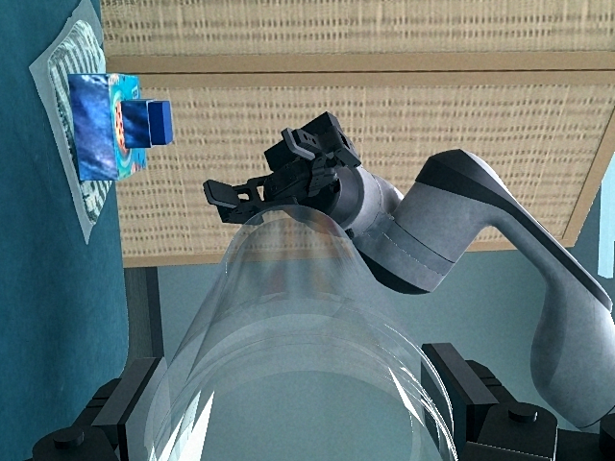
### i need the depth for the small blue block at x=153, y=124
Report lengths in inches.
30.0 inches

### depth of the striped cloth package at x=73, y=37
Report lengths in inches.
28.9 inches

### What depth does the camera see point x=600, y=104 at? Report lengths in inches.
43.3 inches

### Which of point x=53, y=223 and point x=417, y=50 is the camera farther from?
point x=417, y=50

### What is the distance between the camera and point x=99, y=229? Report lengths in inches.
33.0 inches

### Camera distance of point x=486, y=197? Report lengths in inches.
24.4 inches

